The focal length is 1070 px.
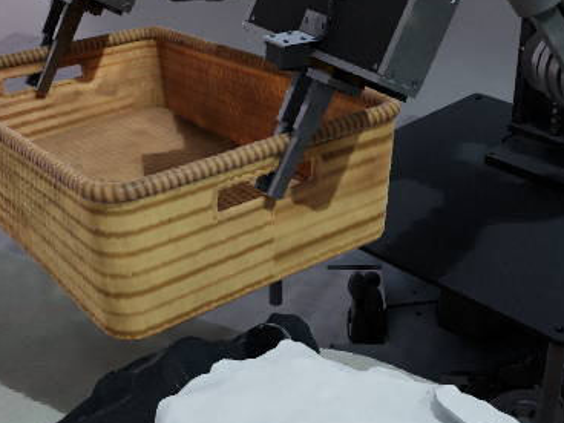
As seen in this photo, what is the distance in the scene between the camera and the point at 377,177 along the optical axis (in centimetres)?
89.7

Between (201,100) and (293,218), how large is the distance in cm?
30.4

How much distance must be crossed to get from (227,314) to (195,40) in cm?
81.7

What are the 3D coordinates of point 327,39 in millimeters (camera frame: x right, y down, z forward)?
(32, -125, 784)

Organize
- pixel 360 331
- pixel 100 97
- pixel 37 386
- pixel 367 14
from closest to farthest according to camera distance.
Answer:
pixel 367 14 < pixel 37 386 < pixel 100 97 < pixel 360 331

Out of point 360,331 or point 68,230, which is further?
point 360,331

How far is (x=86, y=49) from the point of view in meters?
1.12

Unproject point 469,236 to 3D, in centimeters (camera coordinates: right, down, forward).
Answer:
(24.0, 3.3, 138.9)

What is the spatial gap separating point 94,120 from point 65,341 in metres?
0.27

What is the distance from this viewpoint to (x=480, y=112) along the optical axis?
5.672ft

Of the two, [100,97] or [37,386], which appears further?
[100,97]

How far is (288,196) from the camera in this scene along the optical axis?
0.84 meters

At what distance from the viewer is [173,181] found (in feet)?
2.48

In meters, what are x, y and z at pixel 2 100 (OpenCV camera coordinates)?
(-0.284, -0.113, 1.071)

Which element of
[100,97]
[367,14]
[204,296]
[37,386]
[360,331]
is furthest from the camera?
[360,331]

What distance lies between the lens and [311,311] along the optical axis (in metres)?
1.84

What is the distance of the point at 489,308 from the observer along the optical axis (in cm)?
124.9

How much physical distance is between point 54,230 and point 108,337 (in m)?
0.20

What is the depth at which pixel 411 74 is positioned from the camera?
0.76 m

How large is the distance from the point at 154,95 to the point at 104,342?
12.25 inches

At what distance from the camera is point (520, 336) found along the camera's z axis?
150.9 centimetres

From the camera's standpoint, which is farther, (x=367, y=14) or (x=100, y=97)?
(x=100, y=97)

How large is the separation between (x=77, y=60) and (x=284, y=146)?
15.28 inches
